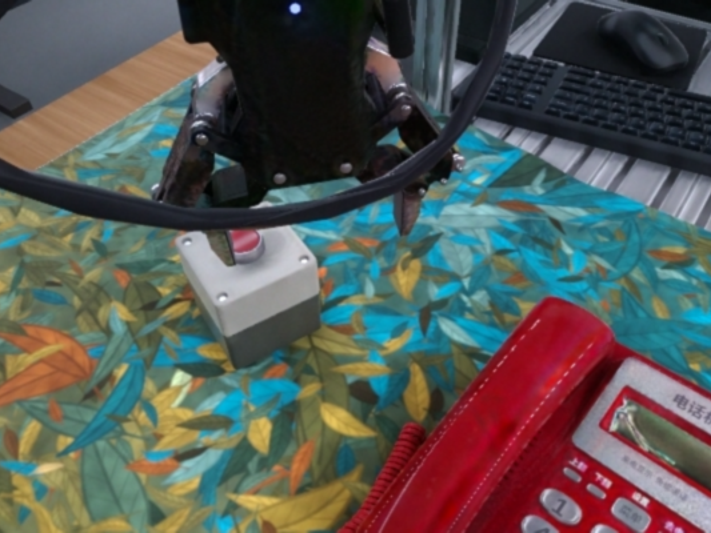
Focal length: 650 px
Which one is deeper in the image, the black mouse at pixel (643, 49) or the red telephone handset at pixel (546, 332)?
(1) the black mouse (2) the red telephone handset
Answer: 1
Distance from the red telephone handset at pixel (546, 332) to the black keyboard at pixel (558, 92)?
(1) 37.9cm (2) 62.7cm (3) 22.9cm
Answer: 1
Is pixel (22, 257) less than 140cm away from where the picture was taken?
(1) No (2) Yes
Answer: 2
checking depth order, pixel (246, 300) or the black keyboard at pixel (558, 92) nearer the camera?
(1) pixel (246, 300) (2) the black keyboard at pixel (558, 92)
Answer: 1
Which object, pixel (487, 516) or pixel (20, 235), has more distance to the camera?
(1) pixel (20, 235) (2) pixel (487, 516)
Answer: 1
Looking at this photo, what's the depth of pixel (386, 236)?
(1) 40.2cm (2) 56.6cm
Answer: 2
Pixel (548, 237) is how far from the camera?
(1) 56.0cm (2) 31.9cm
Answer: 1
